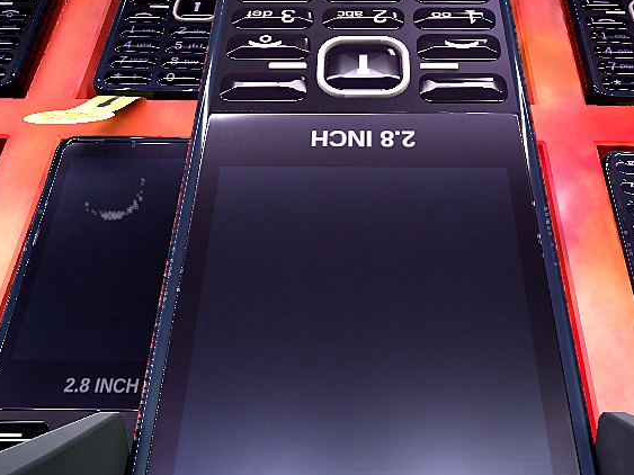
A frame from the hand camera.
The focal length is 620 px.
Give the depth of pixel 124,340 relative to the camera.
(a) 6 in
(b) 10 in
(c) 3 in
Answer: a
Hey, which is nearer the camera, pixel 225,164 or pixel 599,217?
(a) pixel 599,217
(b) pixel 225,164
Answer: b
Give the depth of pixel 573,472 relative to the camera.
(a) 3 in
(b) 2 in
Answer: a
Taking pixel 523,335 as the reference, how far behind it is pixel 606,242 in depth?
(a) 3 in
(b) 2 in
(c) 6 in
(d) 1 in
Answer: a
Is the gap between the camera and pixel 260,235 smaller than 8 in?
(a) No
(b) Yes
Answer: b
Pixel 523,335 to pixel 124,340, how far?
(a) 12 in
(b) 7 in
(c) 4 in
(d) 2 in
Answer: c
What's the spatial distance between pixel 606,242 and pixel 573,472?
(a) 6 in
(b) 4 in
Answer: b
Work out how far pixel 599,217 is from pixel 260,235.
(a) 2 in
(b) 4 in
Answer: b
